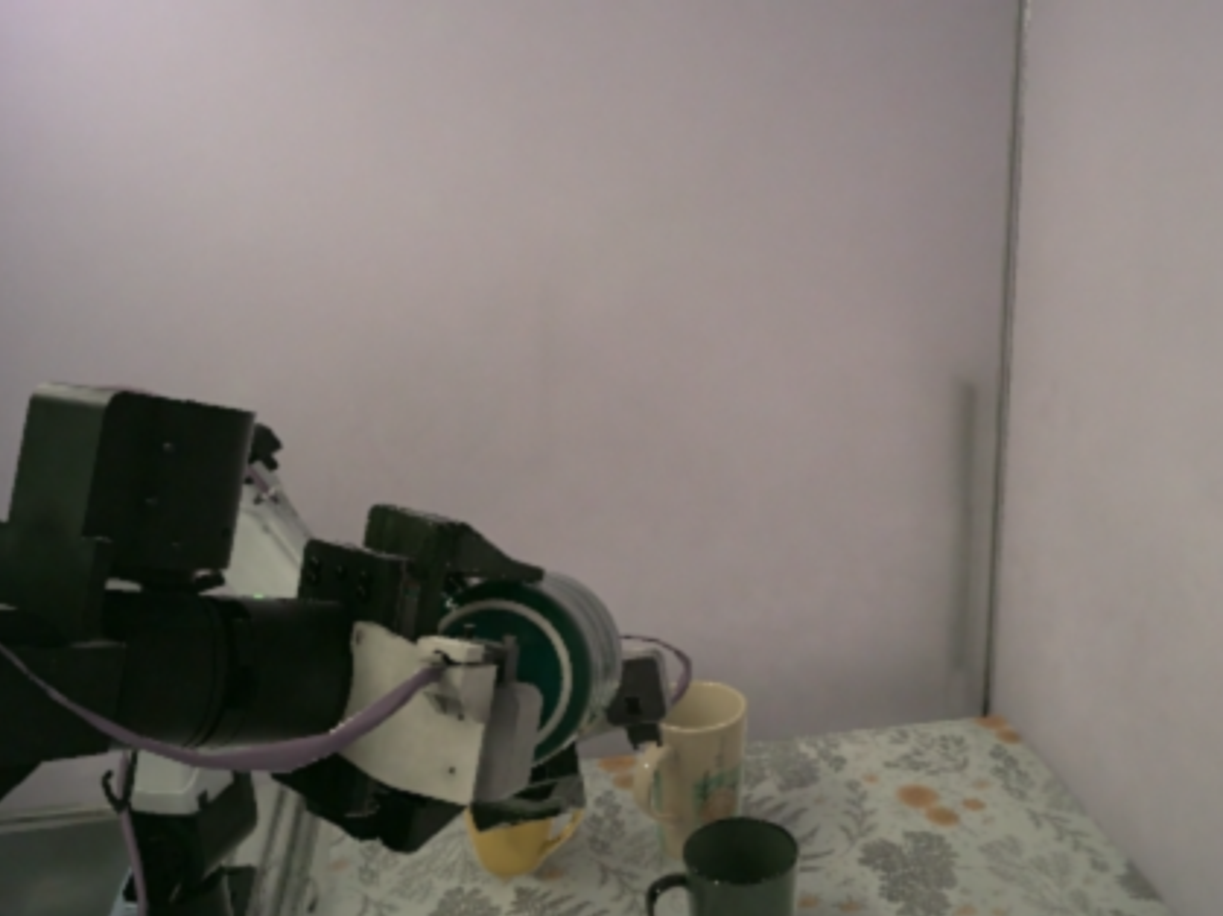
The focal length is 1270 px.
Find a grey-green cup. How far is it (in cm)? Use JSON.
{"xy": [739, 864], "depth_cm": 104.7}
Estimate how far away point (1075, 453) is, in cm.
116.5
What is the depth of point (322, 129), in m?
1.100
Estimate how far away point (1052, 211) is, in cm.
117.6
